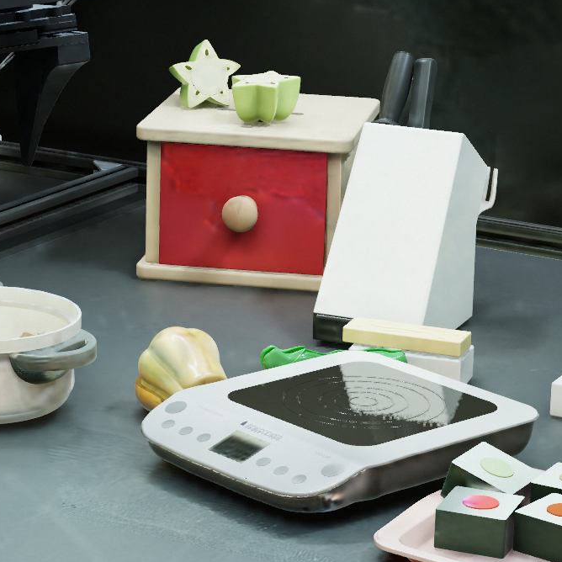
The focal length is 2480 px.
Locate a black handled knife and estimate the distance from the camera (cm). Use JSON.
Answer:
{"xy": [420, 84], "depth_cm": 162.3}

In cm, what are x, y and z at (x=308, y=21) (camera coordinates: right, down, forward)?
(2.1, -19.9, 189.6)

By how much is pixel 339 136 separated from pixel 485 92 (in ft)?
0.645

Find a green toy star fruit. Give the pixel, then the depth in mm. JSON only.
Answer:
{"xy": [212, 80], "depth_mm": 1756}

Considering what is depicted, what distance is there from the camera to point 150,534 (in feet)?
4.142

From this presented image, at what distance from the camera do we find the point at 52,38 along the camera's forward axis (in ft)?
4.820

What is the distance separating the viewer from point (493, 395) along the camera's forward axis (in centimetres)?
139.0

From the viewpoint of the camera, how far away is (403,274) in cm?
157.1

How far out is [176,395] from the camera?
137.6 centimetres

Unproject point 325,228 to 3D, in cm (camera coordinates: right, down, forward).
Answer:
(3.0, -3.6, 169.9)

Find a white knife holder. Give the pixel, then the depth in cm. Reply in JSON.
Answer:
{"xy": [414, 179], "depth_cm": 159.0}

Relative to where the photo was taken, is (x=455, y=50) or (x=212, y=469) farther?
(x=455, y=50)

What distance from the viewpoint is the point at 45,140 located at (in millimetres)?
2045

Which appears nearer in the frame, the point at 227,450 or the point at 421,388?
the point at 227,450

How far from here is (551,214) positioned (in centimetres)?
183.9

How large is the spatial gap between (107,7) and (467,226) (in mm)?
482

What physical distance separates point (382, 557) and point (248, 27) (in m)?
0.762

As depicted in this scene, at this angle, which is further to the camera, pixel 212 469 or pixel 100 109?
pixel 100 109

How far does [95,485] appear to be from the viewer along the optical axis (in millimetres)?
1328

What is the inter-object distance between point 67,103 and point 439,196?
20.74 inches
